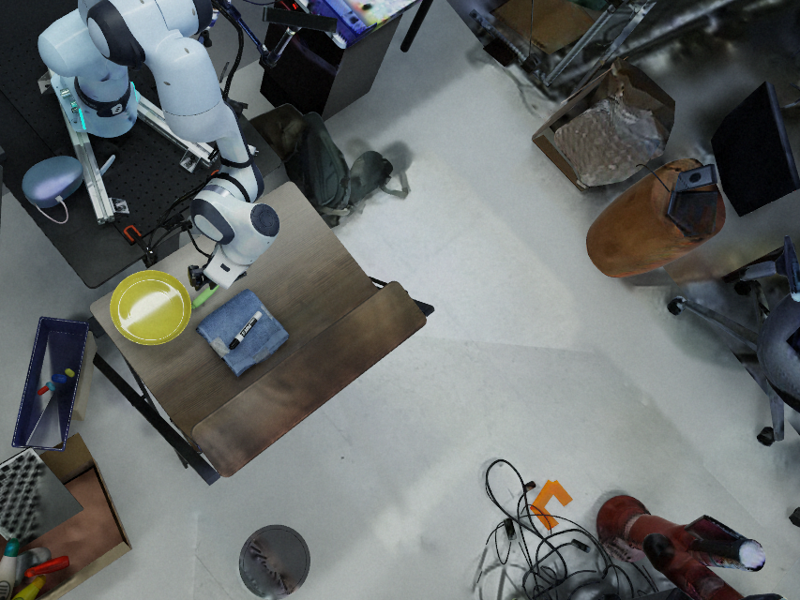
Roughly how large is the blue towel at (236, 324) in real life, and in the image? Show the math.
Actual span: about 17.5 cm
Edges: (220, 306), (266, 359)
Apparent span = sqrt((266 - 220)^2 + (359 - 306)^2) = 70 px
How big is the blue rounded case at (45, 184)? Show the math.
Actual span: about 14.9 cm
Edges: (27, 198), (78, 160)
Apparent span = sqrt((78 - 27)^2 + (198 - 160)^2) = 64 px
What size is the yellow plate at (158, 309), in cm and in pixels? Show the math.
Actual span: about 18.5 cm
Edges: (109, 307), (191, 307)
Apparent span = 191 - 109 = 82 px
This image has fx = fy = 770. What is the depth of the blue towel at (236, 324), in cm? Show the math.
Distance from the camera = focal length * actual span / apparent span = 770 * 17.5 / 70 = 192.5 cm
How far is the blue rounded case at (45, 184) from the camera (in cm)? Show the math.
Distance from the camera = focal length * actual span / apparent span = 770 * 14.9 / 64 = 179.3 cm
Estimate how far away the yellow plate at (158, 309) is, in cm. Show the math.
Distance from the camera = focal length * actual span / apparent span = 770 * 18.5 / 82 = 173.7 cm
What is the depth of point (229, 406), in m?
1.751
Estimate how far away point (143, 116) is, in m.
1.962
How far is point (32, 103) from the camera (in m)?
1.931
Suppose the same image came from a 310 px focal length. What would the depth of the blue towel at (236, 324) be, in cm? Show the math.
Distance from the camera = focal length * actual span / apparent span = 310 * 17.5 / 70 = 77.5 cm
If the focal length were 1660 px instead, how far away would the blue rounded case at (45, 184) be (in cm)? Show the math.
Distance from the camera = focal length * actual span / apparent span = 1660 * 14.9 / 64 = 386.5 cm
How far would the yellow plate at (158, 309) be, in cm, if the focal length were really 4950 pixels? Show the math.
Distance from the camera = focal length * actual span / apparent span = 4950 * 18.5 / 82 = 1116.8 cm
